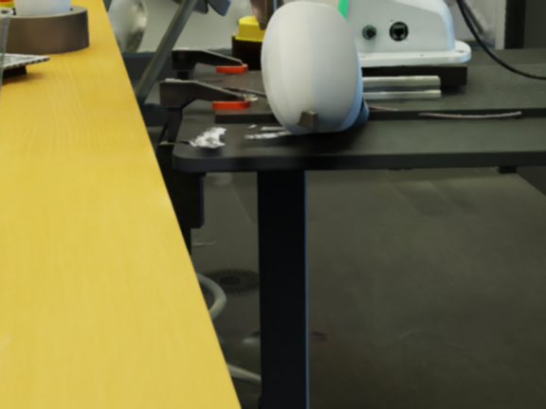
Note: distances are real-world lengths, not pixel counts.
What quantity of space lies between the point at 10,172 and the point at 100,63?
0.501m

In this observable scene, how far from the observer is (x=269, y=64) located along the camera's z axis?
1311mm

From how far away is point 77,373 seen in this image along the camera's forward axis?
27.24 inches

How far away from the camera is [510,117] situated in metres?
1.460

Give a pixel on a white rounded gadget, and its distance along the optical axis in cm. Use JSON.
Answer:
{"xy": [302, 81], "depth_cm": 128.7}

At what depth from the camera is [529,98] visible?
1.506m

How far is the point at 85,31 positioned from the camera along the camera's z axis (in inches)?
65.32

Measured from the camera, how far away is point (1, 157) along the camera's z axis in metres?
1.132

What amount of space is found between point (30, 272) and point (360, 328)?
8.372ft

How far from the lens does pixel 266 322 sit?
1649 mm

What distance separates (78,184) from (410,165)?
0.410 metres

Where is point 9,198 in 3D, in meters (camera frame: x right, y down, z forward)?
(-0.210, -0.005, 1.011)

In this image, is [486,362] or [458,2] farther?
[486,362]

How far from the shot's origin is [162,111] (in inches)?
101.28

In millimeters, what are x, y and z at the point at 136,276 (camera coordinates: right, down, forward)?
(-89, 48, 837)

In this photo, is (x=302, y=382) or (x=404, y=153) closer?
(x=404, y=153)

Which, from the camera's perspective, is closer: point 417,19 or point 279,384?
point 417,19

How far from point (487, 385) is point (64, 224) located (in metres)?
2.215
